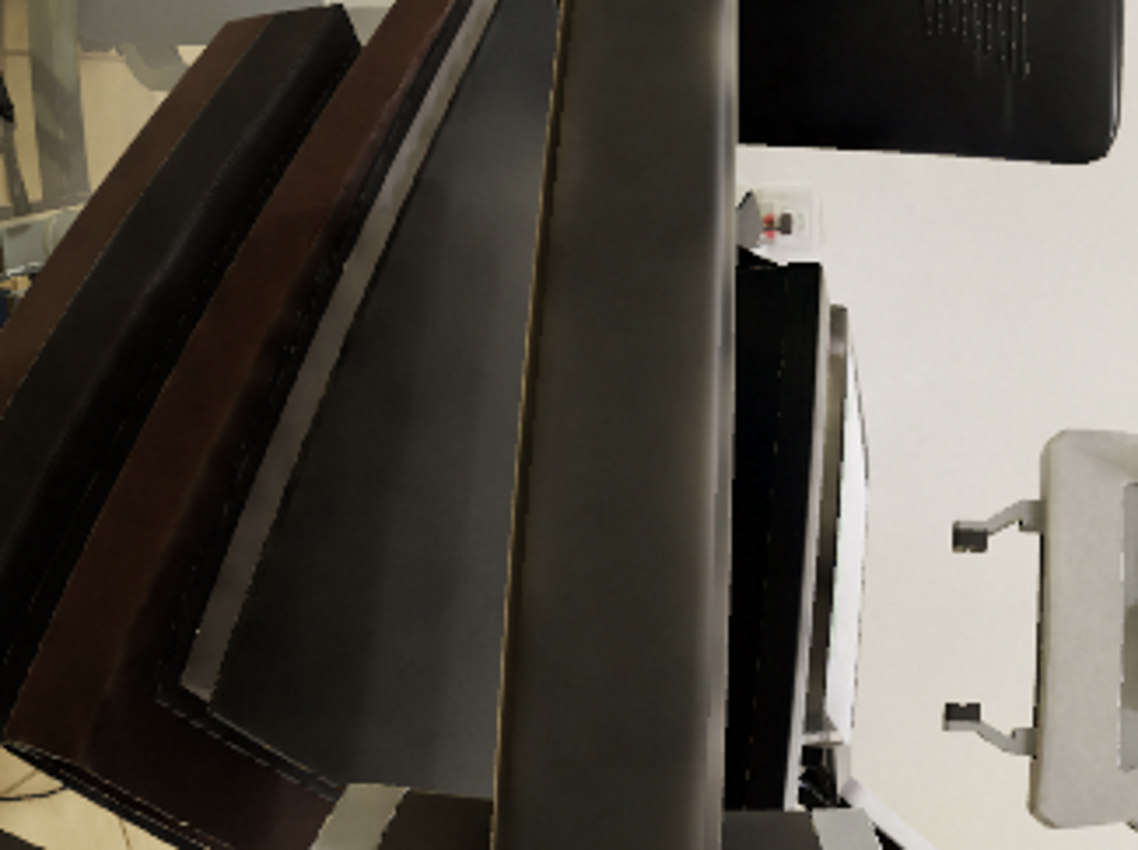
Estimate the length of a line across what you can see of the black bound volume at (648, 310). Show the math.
Physical span: about 1.5 cm
Opposite edges: (528, 305), (735, 315)
Apparent span = sqrt((735 - 528)^2 + (315 - 305)^2) = 207 px
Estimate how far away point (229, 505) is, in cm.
23.7
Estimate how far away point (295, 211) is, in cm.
29.2
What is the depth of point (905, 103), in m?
0.472
